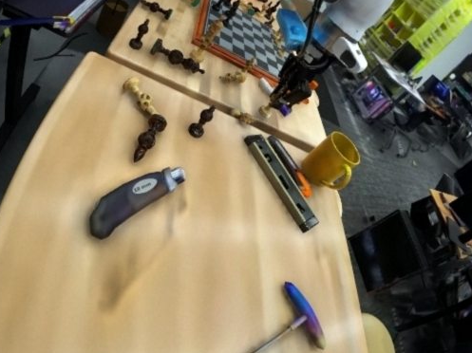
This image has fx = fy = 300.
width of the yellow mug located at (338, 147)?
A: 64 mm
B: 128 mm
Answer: B
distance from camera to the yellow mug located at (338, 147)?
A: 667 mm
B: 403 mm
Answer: A
